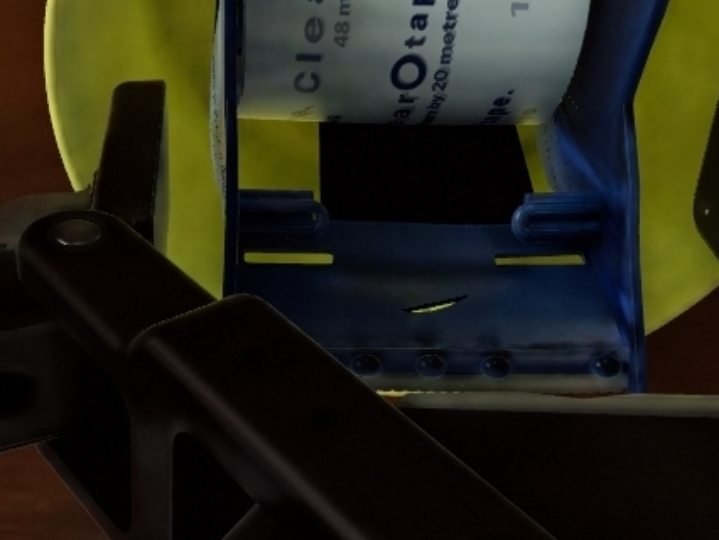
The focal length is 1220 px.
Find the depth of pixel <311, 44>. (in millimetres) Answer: 168 mm
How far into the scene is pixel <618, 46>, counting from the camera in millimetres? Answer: 167 mm
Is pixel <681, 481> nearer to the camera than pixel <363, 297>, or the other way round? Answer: pixel <681, 481>
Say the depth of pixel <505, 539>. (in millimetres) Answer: 82 mm
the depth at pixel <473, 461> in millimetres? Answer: 98 mm
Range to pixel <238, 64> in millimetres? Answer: 204 mm
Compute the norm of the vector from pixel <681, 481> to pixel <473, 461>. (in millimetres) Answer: 15 mm
